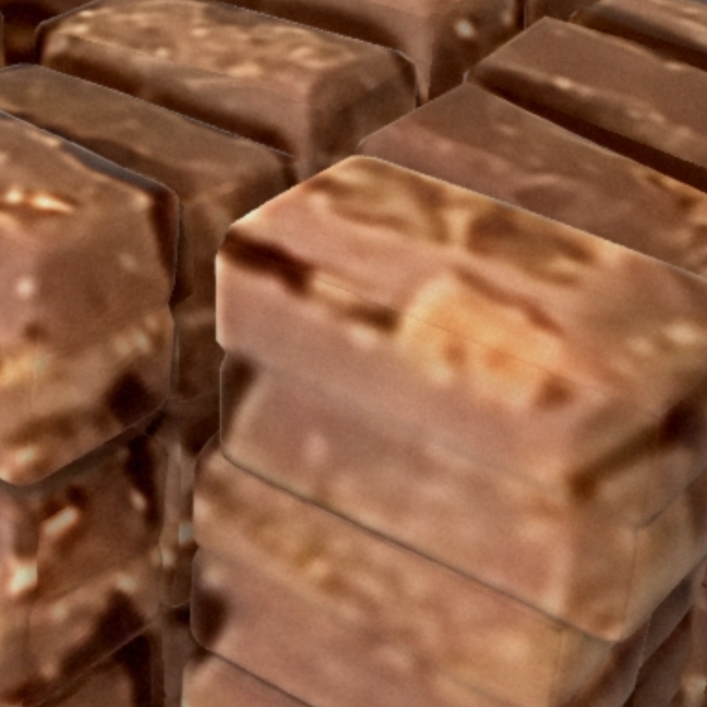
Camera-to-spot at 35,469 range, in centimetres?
22.9 cm, roughly.
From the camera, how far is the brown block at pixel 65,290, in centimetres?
22.2 cm or so.
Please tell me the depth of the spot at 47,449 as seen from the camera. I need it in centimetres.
22.9 cm.
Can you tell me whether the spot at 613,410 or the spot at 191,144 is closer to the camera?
The closer one is the spot at 613,410.
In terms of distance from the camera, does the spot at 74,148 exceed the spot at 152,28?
Nope.
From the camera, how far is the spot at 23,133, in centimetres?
About 24.3 cm from the camera.
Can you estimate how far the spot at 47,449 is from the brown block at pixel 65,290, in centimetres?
Best guess: 2.0 cm.
